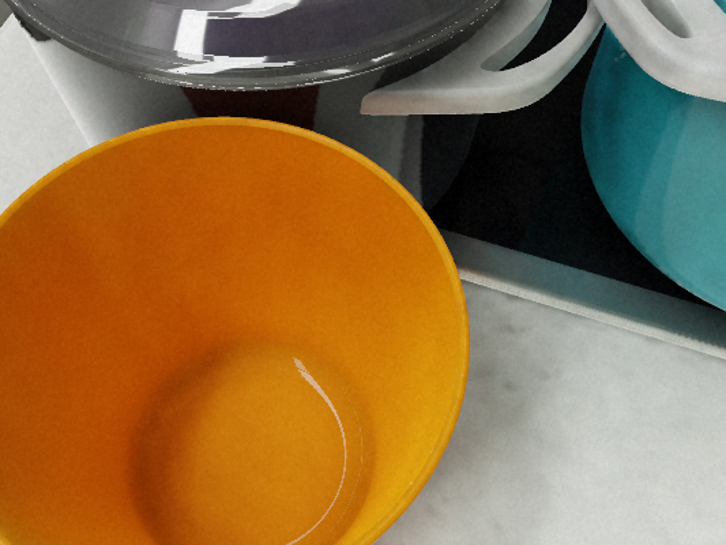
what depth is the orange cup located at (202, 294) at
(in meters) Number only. 0.168
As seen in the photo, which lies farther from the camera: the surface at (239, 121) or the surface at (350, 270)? surface at (350, 270)
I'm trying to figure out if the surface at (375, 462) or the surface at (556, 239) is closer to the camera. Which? surface at (375, 462)
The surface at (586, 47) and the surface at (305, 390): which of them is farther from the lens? surface at (305, 390)
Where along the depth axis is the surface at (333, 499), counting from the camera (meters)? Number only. 0.170
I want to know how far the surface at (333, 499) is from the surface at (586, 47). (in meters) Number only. 0.105
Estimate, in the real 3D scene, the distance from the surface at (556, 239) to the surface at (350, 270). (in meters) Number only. 0.078
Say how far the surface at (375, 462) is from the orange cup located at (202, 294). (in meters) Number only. 0.052
